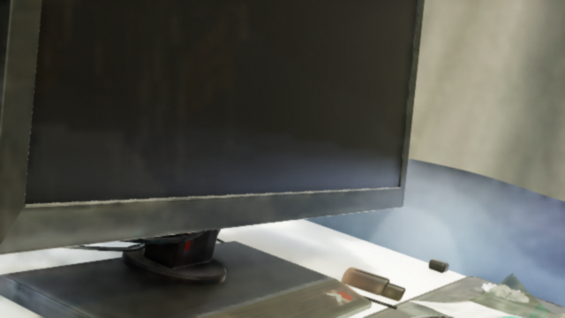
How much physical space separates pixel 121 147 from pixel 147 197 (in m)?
0.039

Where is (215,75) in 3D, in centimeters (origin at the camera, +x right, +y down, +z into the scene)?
(-4.3, -5.4, 48.0)

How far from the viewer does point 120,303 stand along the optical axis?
51.4 centimetres

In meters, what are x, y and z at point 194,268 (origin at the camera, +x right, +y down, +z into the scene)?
(-0.074, 0.092, 0.619)

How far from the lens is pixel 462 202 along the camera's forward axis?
1.001 meters

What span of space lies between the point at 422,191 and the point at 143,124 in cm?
66.6

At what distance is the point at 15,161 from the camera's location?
0.339 metres

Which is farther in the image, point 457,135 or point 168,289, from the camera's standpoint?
point 457,135

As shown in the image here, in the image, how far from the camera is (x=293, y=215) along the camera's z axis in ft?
1.946

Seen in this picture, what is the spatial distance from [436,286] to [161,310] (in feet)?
1.437

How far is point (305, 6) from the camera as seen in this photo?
1.904ft

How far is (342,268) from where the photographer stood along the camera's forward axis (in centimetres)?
83.9

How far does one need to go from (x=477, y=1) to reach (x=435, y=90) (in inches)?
4.91

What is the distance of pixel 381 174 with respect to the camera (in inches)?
30.20

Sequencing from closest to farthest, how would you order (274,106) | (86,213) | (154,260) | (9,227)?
(9,227) → (86,213) → (274,106) → (154,260)

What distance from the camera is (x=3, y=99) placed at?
330 mm

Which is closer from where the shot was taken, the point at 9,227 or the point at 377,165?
the point at 9,227
